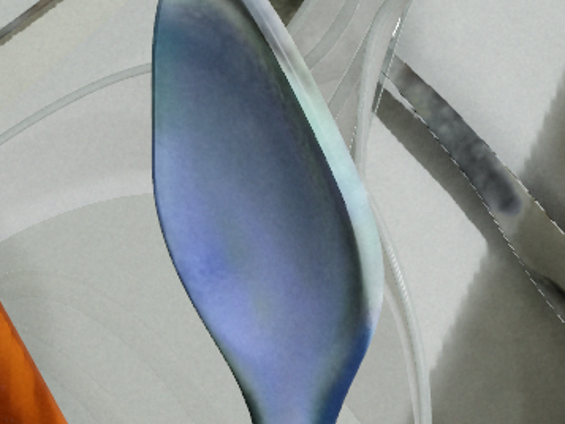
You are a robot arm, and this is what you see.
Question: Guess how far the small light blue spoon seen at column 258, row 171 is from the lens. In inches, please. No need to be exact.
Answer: roughly 4 inches

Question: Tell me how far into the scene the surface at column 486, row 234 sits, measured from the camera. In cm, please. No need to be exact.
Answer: roughly 25 centimeters

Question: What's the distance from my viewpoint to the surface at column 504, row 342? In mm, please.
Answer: roughly 237 millimeters

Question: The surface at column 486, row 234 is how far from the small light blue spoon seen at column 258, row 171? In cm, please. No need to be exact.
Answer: roughly 16 centimeters

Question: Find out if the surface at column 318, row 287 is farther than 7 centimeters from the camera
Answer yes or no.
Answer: yes

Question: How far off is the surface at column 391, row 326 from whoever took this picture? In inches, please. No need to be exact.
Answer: roughly 10 inches

